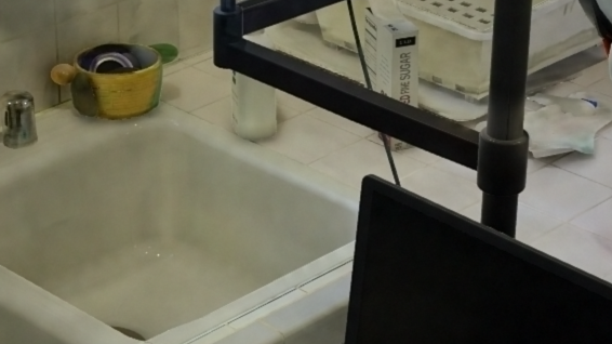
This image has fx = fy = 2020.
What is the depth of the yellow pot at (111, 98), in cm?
268.1
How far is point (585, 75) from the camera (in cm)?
286.4
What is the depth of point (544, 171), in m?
2.584
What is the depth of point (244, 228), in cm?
264.0
